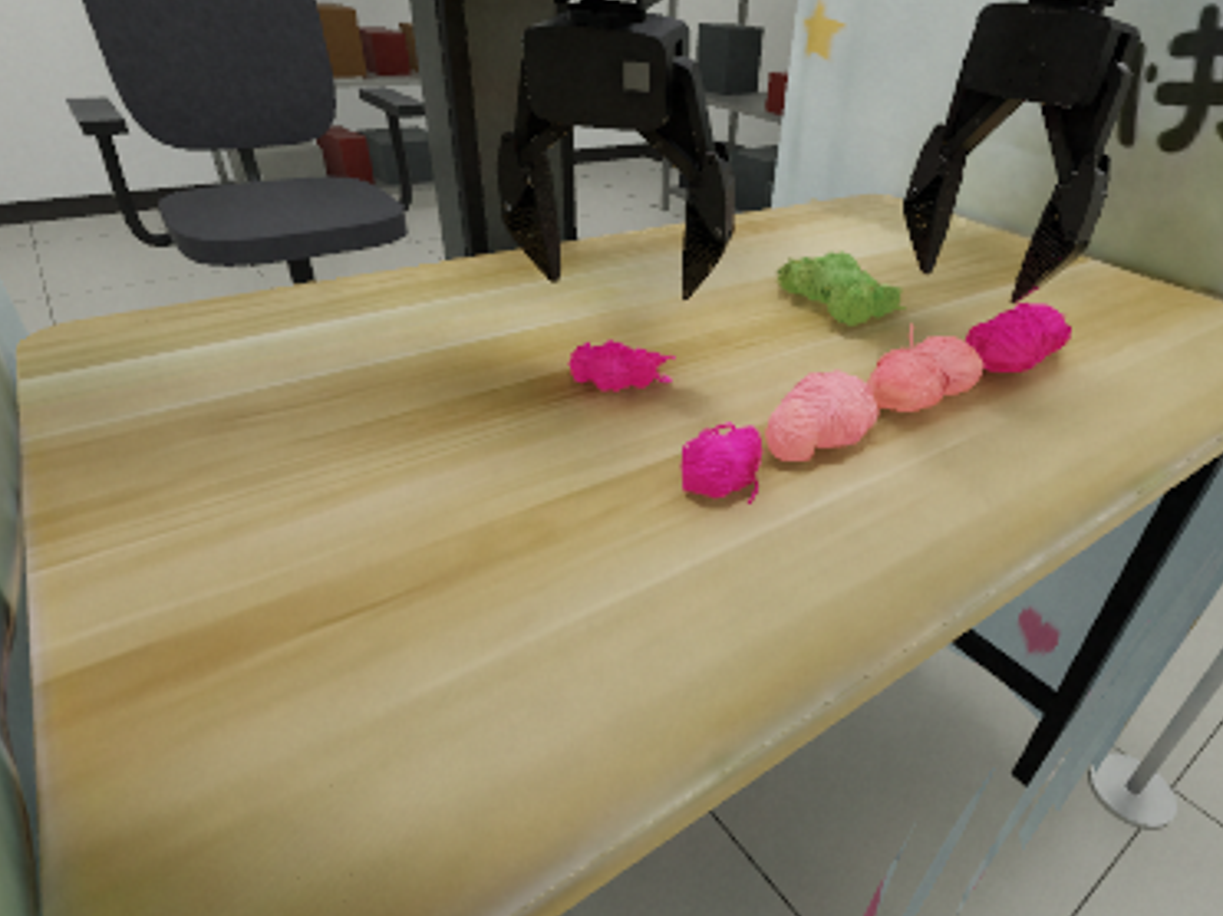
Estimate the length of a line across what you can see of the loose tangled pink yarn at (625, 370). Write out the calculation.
True span ≈ 7.4 cm
Opposite edges: (570, 356), (668, 382)
Span in pixels = √((668 − 570)² + (382 − 356)²) = 101 px
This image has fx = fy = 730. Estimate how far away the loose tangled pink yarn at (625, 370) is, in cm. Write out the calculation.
Depth = focal length × true span / span in pixels = 730 × 7.4 / 101 = 53.5 cm
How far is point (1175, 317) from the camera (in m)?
0.721
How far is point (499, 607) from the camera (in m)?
0.351
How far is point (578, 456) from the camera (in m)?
0.460
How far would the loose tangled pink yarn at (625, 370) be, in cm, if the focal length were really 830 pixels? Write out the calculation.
Depth = focal length × true span / span in pixels = 830 × 7.4 / 101 = 60.8 cm
